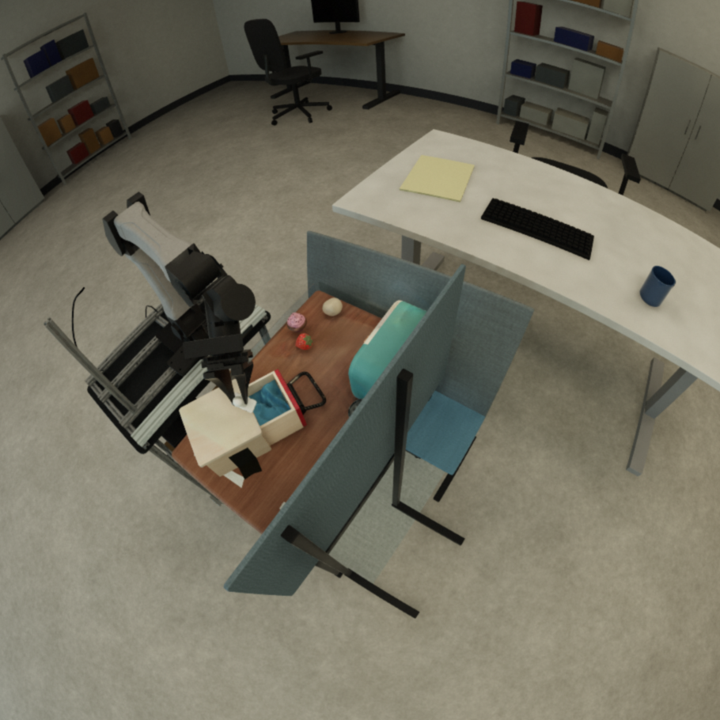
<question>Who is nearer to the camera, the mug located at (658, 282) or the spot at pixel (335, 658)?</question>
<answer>mug located at (658, 282)</answer>
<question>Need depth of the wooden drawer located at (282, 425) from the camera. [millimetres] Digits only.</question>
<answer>806</answer>
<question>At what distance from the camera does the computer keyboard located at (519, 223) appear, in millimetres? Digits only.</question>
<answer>1103</answer>
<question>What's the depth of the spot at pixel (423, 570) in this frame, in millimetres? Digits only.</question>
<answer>1240</answer>
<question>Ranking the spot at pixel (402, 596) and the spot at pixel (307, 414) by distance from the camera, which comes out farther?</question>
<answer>spot at pixel (402, 596)</answer>
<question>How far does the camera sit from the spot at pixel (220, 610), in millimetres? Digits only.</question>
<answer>1180</answer>
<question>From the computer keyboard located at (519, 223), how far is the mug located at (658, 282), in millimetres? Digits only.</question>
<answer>455</answer>
